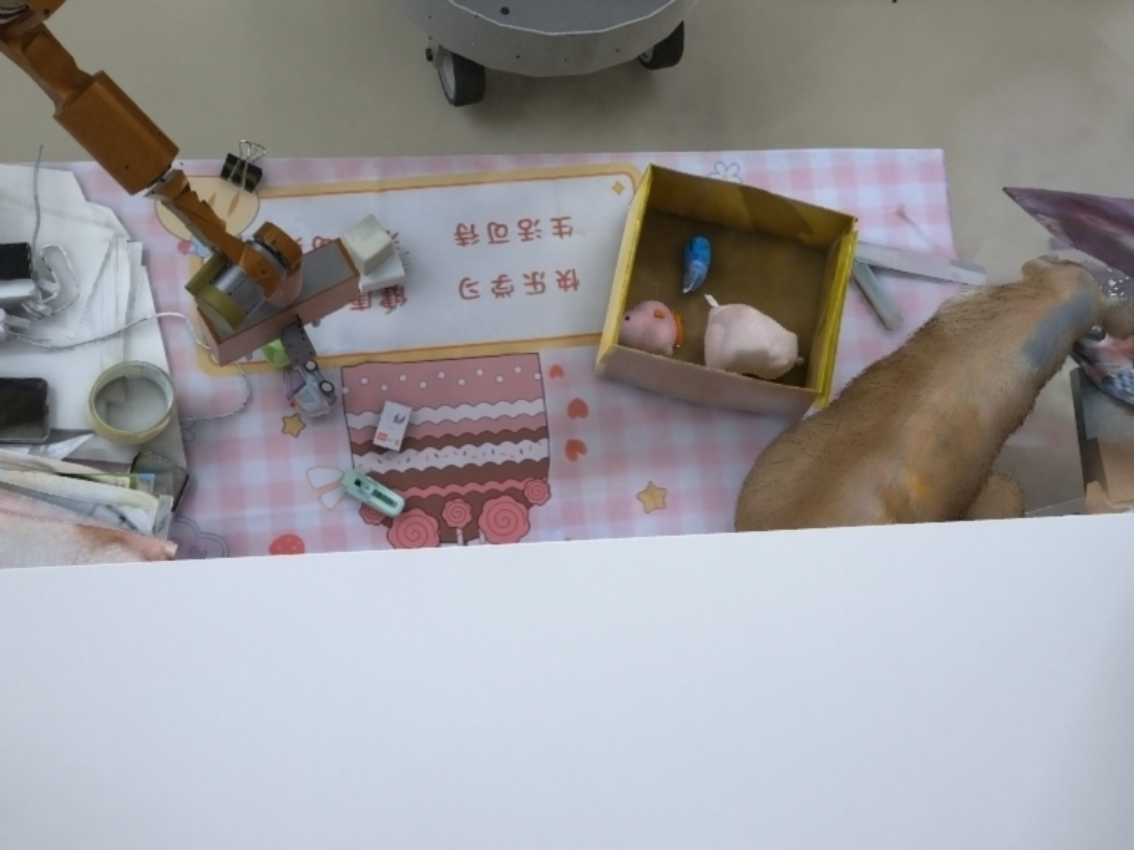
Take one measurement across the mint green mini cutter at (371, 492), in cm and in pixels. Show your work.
True size: about 7.0 cm
Edge pixels: (344, 476), (401, 510)
Size in pixels = sqrt((401 - 344)^2 + (510 - 476)^2) = 66 px
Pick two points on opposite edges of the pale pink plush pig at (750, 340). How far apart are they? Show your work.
True size: about 10.2 cm
Edge pixels: (705, 330), (797, 352)
Size in pixels = sqrt((797 - 705)^2 + (352 - 330)^2) = 95 px
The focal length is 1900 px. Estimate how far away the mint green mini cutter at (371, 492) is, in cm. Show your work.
Depth = focal length * true size / size in pixels = 1900 * 7.0 / 66 = 201.5 cm
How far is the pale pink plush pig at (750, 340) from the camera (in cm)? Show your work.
Depth = focal length * true size / size in pixels = 1900 * 10.2 / 95 = 204.0 cm
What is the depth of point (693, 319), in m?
2.113
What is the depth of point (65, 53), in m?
1.605
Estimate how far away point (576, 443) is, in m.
2.066
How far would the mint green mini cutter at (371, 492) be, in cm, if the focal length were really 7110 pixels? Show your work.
Depth = focal length * true size / size in pixels = 7110 * 7.0 / 66 = 754.1 cm
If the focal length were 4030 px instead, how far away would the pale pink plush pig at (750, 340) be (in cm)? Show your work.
Depth = focal length * true size / size in pixels = 4030 * 10.2 / 95 = 432.7 cm
